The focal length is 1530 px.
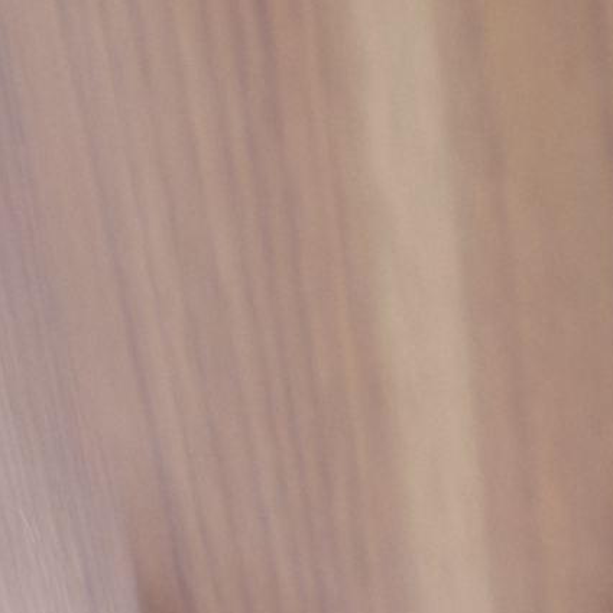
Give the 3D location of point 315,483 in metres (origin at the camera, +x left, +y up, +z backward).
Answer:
(-0.001, -0.019, -0.167)

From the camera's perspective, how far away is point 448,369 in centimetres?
13.8

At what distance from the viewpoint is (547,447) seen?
129 mm

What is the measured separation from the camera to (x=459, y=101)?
0.126m

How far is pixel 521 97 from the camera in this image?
119mm

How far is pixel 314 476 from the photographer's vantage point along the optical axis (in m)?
0.167

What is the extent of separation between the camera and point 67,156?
0.655 ft

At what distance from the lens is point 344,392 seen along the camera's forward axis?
0.511 ft

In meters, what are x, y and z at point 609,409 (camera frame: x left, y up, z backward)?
(-0.024, -0.008, -0.120)

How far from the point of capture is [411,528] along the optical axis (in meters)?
0.152

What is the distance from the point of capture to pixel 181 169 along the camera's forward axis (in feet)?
0.567
